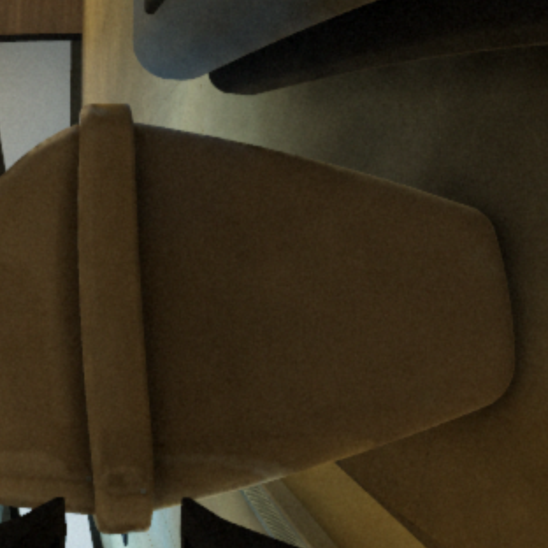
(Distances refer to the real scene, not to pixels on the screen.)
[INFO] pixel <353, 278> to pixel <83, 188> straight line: 0.13 m
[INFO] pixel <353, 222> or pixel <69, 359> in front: Pixel <69, 359>
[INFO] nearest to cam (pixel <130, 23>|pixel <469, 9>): Pixel <469, 9>
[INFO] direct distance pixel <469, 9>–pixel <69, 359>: 0.23 m
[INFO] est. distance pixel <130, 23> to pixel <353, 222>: 1.67 m
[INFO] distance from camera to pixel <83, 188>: 0.18 m
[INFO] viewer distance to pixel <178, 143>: 0.21 m
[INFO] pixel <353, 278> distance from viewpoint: 0.24 m
